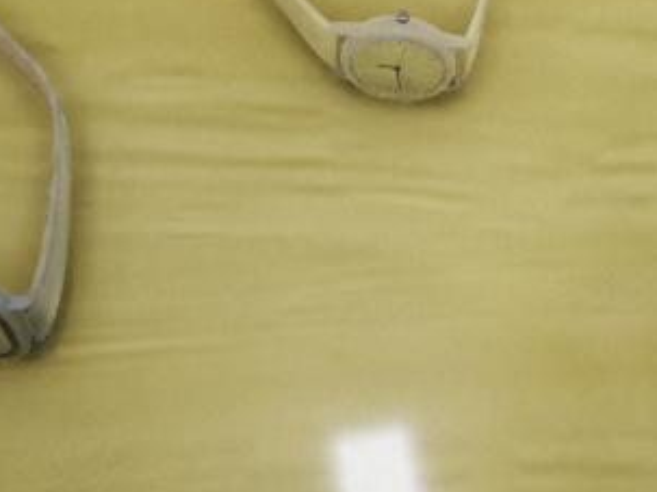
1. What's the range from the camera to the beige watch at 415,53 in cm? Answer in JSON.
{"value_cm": 28.5}
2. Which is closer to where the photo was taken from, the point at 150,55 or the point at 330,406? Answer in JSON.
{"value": "point at 330,406"}
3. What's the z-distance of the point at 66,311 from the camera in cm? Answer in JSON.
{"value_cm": 28.9}
